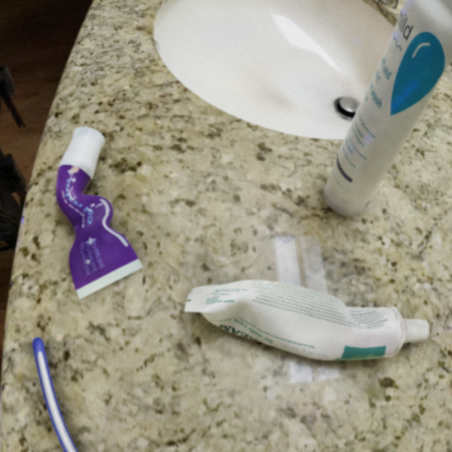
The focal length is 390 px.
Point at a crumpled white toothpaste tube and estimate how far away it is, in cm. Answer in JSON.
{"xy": [266, 310], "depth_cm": 23.0}
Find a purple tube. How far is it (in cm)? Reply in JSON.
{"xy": [90, 265], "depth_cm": 26.0}
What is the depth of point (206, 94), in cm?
49.6
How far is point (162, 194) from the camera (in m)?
0.296
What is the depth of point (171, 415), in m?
0.230
